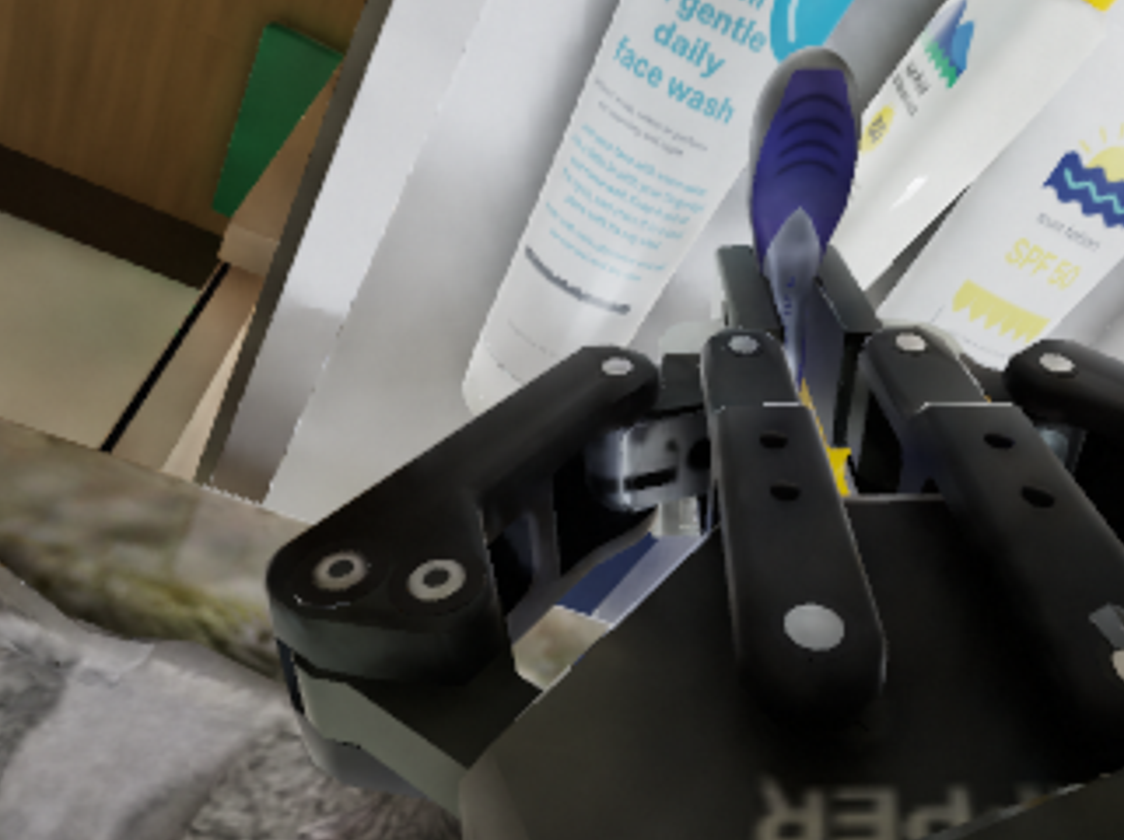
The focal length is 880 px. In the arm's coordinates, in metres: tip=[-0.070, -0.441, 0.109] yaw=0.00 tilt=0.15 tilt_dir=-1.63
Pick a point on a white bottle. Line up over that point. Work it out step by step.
White bottle: at (1031, 43)
Where the gripper would land: (741, 155)
Gap right in the picture ≈ 0.055 m
Gap up in the picture ≈ 0.033 m
Picture right, in the arm's axes = (cos(yaw), sin(yaw)) = (cos(0.00), sin(0.00)) = (1.000, 0.000)
Picture up, in the arm's axes = (-sin(yaw), cos(yaw)) = (0.000, 1.000)
Move = gap right * picture right + gap up * picture up = 0.055 * (1.000, 0.000) + 0.033 * (0.000, 1.000) = (0.055, 0.033) m
New position = tip + move = (-0.070, -0.441) + (0.055, 0.033) = (-0.015, -0.408) m
Distance to move = sqrt(0.055^2 + 0.033^2) = 0.064 m
Lined up before moving (within 0.02 m)? 0.064 >= 0.02, so no
